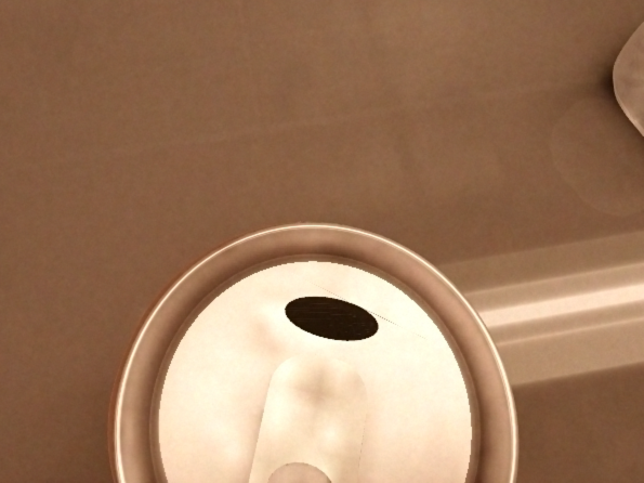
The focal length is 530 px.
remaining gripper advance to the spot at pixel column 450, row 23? 17.9 centimeters.
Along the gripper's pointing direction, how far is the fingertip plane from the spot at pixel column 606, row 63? 16.3 centimeters.
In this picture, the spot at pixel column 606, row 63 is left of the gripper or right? Right.
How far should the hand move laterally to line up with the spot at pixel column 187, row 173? Left by 4.5 centimeters.
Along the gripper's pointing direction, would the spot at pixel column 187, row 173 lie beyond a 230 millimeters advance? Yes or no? No.
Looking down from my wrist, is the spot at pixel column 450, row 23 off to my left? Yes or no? No.
